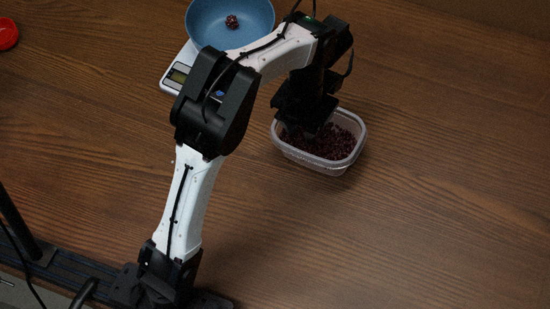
the clear plastic container at (x=341, y=116) distance from lens: 1.70m
point (x=199, y=64) depth value: 1.31m
point (x=409, y=72) camera distance: 1.82m
distance from the clear plastic container at (x=341, y=116) to point (x=224, y=221): 0.28m
